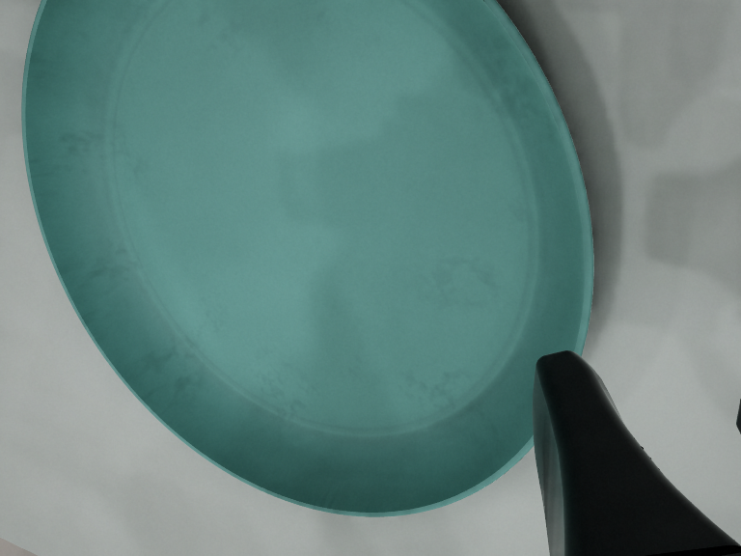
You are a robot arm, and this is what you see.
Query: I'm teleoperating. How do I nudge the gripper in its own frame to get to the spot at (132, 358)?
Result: Left: 5.6 inches, down: 2.8 inches, forward: 5.2 inches
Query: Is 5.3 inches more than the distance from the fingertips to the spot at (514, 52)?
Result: Yep
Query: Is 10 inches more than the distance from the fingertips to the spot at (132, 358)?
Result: Yep
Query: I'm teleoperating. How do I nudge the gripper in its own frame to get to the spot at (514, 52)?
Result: Left: 0.6 inches, up: 2.0 inches, forward: 2.5 inches
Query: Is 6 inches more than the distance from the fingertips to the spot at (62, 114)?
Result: Nope
